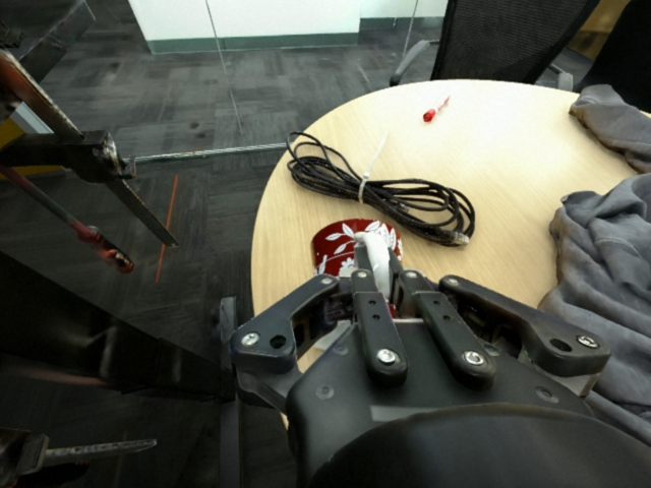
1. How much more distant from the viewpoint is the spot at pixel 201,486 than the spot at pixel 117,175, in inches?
Around 20.0 inches.
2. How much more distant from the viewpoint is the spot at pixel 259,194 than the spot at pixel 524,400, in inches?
Around 52.7 inches.
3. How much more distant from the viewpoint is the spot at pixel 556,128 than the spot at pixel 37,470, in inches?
Around 14.9 inches.
